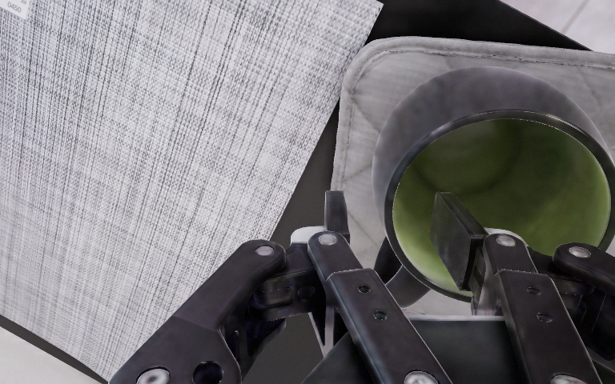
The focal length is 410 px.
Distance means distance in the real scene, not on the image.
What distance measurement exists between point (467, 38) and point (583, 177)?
0.106 m

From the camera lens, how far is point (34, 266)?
40.9cm

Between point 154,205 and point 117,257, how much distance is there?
0.247 feet

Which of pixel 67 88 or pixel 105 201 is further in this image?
pixel 105 201

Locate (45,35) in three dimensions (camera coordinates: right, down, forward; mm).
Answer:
(-196, -117, 307)

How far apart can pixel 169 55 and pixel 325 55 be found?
11.3 cm

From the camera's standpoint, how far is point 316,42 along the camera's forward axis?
265 mm

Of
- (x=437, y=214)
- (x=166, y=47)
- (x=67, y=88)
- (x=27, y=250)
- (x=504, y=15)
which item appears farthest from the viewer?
(x=27, y=250)

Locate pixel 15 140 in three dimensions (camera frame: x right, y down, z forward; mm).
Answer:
(-251, -44, 353)

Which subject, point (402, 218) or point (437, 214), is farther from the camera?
point (402, 218)

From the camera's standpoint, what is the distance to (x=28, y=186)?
1.215 feet

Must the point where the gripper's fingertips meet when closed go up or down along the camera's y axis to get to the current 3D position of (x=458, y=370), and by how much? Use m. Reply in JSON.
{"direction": "down", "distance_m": 0.027}

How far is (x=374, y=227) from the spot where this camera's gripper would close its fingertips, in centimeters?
13.1

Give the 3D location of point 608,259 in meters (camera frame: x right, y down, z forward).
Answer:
(0.082, 0.019, 0.113)

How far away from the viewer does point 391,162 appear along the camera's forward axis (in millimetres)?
175

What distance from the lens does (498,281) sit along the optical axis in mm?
101

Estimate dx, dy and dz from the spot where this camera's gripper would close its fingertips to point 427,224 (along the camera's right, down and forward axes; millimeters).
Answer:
(41, 12, 82)

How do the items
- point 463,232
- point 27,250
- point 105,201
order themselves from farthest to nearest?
1. point 27,250
2. point 105,201
3. point 463,232

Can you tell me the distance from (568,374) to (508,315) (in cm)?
1.8

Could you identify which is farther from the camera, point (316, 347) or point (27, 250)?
point (27, 250)

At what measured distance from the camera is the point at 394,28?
0.255 meters

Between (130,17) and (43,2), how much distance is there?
69 mm

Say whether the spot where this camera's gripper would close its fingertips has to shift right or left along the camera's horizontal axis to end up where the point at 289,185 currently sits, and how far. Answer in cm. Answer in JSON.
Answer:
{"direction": "left", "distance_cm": 4.6}

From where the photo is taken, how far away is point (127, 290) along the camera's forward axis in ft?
1.287

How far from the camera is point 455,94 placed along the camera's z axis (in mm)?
171

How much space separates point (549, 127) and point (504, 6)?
0.249ft

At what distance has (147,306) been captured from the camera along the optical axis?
39.4 cm
